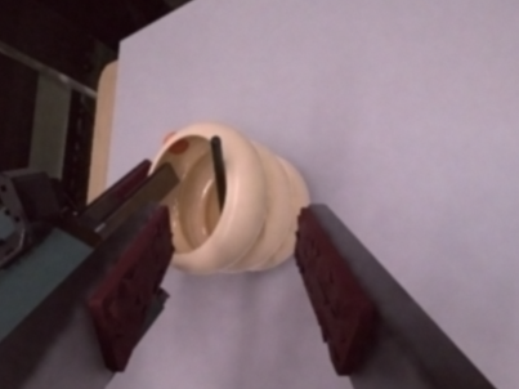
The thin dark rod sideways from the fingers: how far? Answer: 0.9 centimeters to the left.
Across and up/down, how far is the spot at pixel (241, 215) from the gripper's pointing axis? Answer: 0.3 centimeters to the right and 2.1 centimeters down.
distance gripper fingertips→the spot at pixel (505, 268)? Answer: Approximately 17.8 centimeters.
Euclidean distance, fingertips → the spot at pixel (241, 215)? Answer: Approximately 6.4 centimeters.
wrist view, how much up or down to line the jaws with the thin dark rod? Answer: 1.8 centimeters up.
